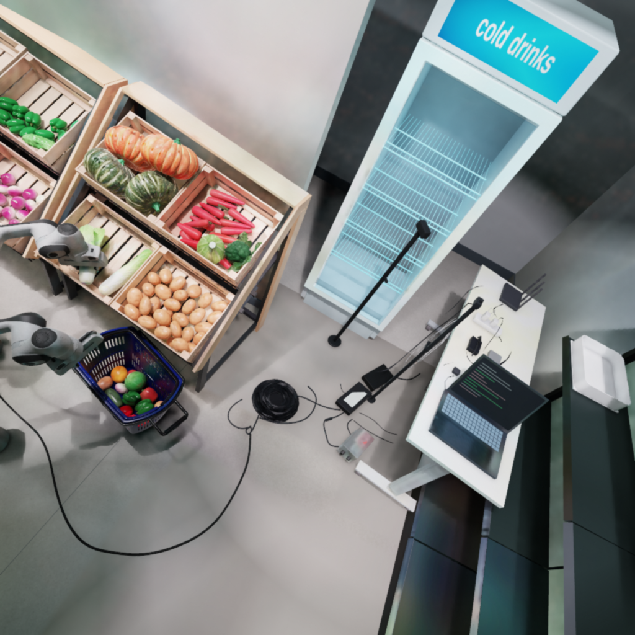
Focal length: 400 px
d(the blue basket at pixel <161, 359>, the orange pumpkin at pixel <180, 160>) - 91 centimeters
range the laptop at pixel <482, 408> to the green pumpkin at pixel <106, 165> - 197 centimeters
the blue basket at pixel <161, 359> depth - 191 centimeters
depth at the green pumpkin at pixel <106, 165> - 168 centimeters
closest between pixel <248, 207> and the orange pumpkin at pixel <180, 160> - the orange pumpkin at pixel <180, 160>
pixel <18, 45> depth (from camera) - 185 centimeters
